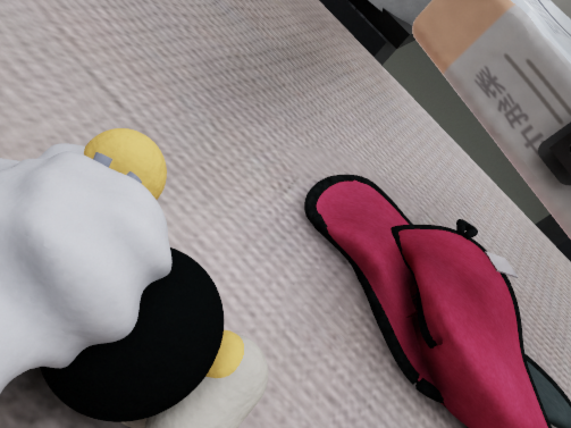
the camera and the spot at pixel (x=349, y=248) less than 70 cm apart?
Yes
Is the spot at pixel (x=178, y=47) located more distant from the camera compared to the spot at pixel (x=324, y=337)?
Yes
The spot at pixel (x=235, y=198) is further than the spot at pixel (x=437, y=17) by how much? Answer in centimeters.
6.2
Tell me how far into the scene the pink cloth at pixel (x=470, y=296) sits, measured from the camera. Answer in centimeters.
30.6
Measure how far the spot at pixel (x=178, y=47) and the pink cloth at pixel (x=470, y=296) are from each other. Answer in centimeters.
25.6
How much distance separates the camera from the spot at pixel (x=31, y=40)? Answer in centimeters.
28.9
